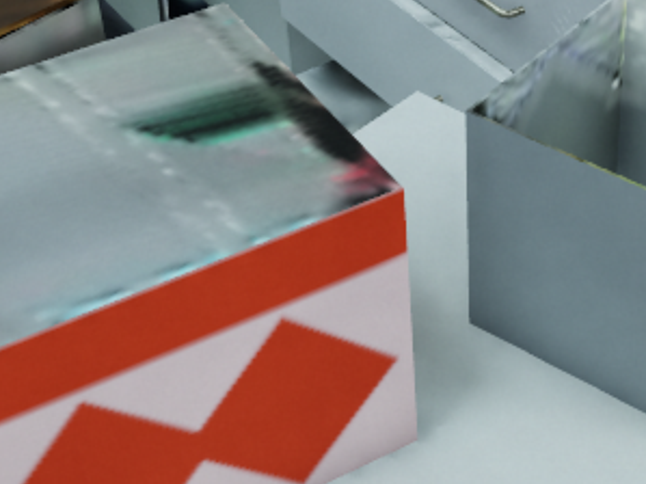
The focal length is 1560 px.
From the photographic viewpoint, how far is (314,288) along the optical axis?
1.843 ft

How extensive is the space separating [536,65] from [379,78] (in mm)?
1026

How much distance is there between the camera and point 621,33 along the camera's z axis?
0.691m

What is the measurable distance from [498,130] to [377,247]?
0.080 meters

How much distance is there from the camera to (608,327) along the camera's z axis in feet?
2.061

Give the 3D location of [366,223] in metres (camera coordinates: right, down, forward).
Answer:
(0.015, -0.007, 0.556)

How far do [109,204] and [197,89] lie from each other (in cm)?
7.3

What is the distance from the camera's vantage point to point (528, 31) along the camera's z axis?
1406 mm

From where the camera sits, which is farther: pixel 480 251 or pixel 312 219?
pixel 480 251

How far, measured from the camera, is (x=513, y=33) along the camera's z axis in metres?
1.430

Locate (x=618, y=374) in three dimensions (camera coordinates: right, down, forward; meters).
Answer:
(0.122, 0.055, 0.640)

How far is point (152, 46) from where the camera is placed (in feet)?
2.084

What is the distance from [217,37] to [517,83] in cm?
12.3

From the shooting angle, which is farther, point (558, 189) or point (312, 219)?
point (558, 189)

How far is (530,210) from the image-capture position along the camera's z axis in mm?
622

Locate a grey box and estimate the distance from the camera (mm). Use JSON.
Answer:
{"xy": [618, 165], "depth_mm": 742}

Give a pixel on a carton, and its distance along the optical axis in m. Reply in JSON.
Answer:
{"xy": [52, 329], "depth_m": 0.515}

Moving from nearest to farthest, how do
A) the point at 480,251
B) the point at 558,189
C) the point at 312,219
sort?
the point at 312,219
the point at 558,189
the point at 480,251

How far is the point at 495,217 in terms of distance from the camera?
2.097 feet
